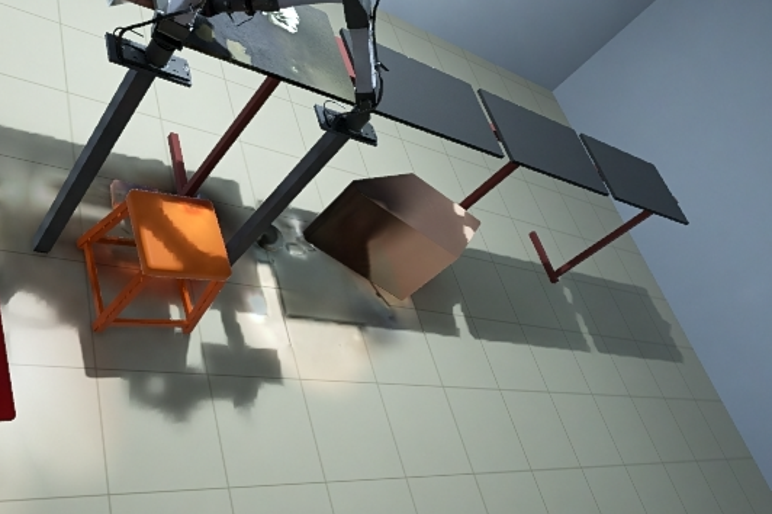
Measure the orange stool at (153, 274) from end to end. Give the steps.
Actual size ≈ 45.7 cm
Opposite edges: (153, 326), (155, 191)
Size in the image = √((155 − 153)² + (326 − 191)²) = 135 px
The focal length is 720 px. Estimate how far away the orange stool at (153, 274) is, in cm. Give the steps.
Distance from the camera = focal length × actual size / size in the image = 720 × 45.7 / 135 = 243.7 cm
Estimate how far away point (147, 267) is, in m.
2.116
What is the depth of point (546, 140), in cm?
318.4
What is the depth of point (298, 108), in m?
3.760
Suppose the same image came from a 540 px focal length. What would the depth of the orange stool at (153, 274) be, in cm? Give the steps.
Distance from the camera = focal length × actual size / size in the image = 540 × 45.7 / 135 = 182.8 cm
